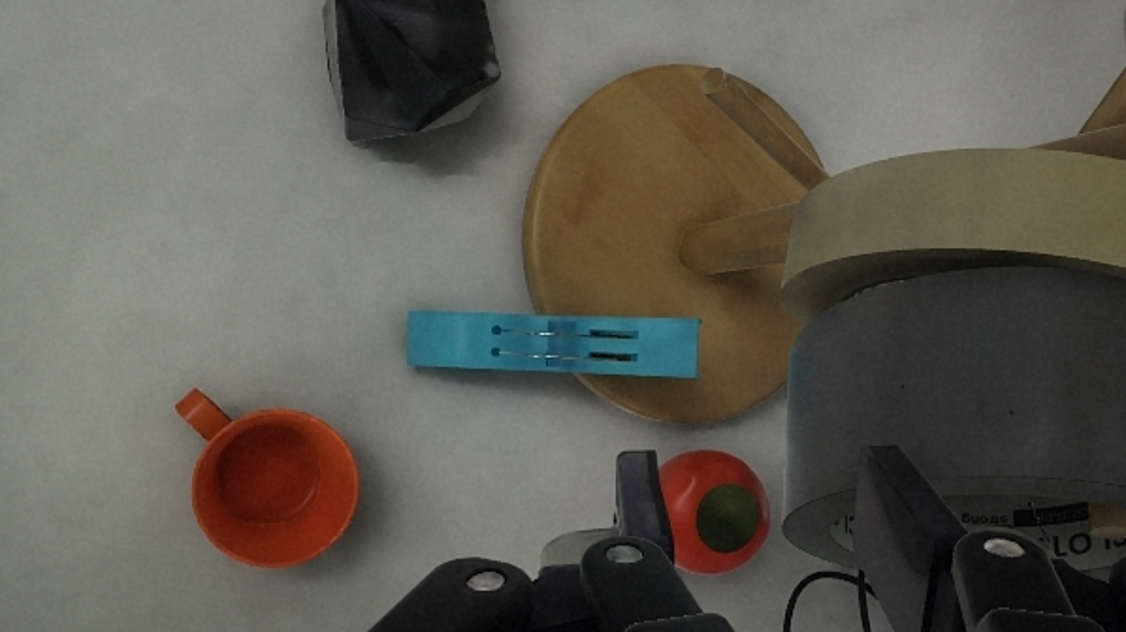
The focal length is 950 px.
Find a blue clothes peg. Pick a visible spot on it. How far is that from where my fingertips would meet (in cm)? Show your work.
Where the fingertips would meet: at (753, 495), depth ≈ 17.3 cm
Blue clothes peg: at (541, 343), depth ≈ 38.3 cm
Ahead = object depth - fingertip depth = 38.3 - 17.3 = 21.0 cm
Right of the fingertips ≈ -5.0 cm
Down from the fingertips ≈ -4.2 cm
Straight-line distance = √(ahead² + right² + down²) = √(21.0² + (-5.0)² + (-4.2)²) = 22.0 cm
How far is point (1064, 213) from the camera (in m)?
0.207
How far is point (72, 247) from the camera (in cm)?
35.1
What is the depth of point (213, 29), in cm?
36.5
